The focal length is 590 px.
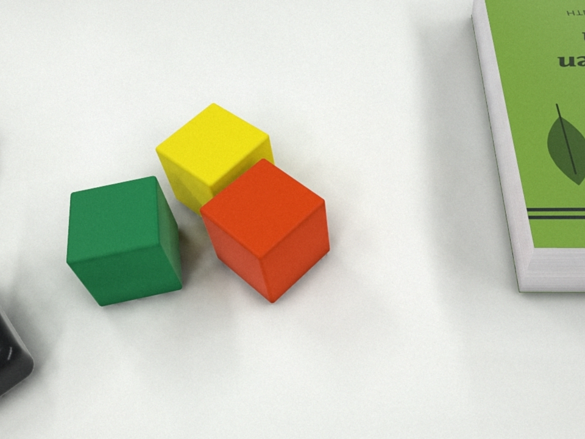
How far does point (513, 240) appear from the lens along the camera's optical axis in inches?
13.30

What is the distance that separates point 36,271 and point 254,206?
0.152 meters

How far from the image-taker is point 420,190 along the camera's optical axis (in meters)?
0.377

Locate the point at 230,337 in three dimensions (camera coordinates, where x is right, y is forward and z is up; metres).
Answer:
(-0.034, 0.330, -0.065)

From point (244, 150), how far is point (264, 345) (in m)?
0.111

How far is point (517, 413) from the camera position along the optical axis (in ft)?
0.946

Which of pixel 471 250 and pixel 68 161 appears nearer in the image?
pixel 471 250

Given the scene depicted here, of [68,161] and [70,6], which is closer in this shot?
[68,161]

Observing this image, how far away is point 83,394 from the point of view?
320mm

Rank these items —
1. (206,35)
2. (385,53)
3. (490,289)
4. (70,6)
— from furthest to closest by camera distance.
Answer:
(70,6) > (206,35) > (385,53) > (490,289)

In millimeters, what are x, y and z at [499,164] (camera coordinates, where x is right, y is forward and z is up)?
(131, 374, 35)

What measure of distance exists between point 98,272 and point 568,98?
287 mm

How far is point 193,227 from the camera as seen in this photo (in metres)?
0.379

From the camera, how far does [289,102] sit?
0.439 m

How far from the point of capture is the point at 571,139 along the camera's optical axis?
0.328 m

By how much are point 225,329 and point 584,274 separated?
19.4 centimetres

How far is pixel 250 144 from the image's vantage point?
348 millimetres
